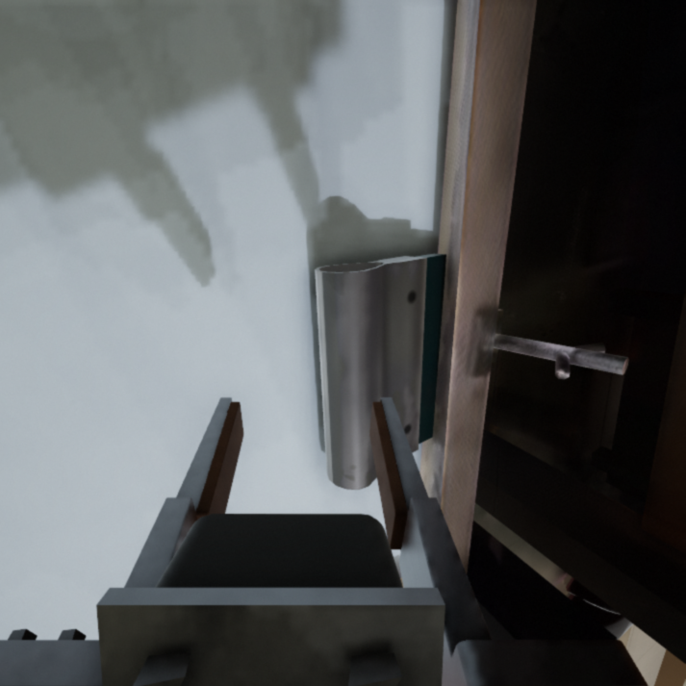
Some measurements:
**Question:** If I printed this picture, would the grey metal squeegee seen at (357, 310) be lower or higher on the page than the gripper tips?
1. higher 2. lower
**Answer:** 1

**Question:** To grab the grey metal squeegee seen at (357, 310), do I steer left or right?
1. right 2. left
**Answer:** 1

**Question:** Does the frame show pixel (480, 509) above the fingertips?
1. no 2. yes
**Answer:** 1

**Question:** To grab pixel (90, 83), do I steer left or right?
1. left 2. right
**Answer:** 1

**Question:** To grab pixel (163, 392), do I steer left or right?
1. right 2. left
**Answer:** 2

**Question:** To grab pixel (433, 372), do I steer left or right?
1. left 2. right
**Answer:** 2

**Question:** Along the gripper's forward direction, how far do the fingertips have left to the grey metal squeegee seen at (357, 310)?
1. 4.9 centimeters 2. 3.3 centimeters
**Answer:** 1

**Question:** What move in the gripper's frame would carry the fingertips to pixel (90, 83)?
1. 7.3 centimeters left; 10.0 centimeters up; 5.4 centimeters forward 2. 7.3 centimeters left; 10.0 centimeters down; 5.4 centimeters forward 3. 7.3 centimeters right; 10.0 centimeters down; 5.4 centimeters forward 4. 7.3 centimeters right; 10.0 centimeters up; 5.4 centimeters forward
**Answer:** 1

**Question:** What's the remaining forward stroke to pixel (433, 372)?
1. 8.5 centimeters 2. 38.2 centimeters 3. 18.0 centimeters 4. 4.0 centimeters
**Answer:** 1

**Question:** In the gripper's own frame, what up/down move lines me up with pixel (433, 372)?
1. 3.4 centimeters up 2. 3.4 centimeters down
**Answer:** 2

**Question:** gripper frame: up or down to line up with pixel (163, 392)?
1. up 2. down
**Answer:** 2

